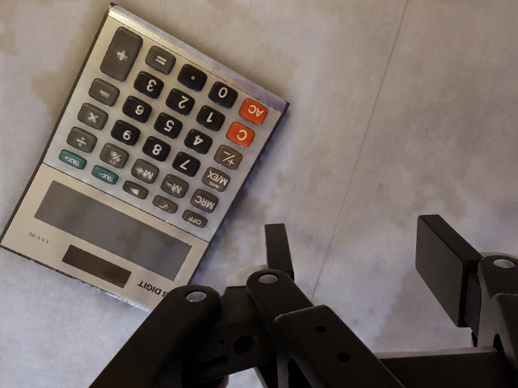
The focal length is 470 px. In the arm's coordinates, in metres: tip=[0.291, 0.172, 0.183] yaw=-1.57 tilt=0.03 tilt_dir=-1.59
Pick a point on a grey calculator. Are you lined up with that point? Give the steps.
Grey calculator: pixel (167, 196)
Spot straight below the gripper: (306, 163)
Error right in the image ≈ -0.078 m
Error up in the image ≈ -0.009 m
Image right, in the arm's axes = (cos(yaw), sin(yaw)) = (cos(-1.57), sin(-1.57)) = (0.001, -1.000)
Image up, in the arm's axes = (-sin(yaw), cos(yaw)) = (1.000, 0.001)
Move = error right × image right + error up × image up = -0.078 × (0.001, -1.000) + (-0.009) × (1.000, 0.001) = (-0.009, 0.078) m
Goal = tip + move = (0.291, 0.172) + (-0.009, 0.078) = (0.282, 0.250) m
Distance to move = √((-0.009)² + 0.078²) = 0.079 m
Lined up (within 0.02 m)? 0.079 ≥ 0.02, so no
